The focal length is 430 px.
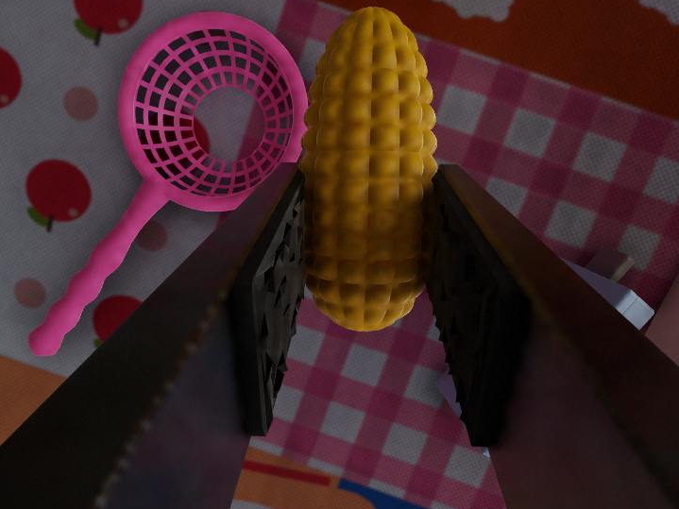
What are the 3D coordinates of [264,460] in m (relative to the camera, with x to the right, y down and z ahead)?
(-0.034, 0.095, 0.199)

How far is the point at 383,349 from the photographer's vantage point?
0.625 feet

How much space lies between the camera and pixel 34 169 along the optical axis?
18.6 cm

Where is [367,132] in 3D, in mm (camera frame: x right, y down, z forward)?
(5, -21, 74)

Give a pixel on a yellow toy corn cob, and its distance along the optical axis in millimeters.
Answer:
(369, 198), 76 millimeters

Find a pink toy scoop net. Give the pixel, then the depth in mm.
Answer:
[158,194], 160 mm

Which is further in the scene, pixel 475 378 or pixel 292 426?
pixel 292 426

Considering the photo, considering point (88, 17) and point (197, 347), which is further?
point (88, 17)

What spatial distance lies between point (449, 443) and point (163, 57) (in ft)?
0.681

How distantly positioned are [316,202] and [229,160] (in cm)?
11.3

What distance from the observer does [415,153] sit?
7.7 centimetres

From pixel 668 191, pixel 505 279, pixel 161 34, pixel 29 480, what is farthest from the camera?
pixel 668 191

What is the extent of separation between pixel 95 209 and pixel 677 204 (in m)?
0.243

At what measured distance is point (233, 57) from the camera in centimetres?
16.9

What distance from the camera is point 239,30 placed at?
0.152 meters

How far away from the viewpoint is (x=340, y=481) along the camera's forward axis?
7.86 inches

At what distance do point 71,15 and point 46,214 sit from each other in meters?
0.085

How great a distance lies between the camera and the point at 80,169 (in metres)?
0.184

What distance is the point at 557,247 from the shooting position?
18.2 centimetres
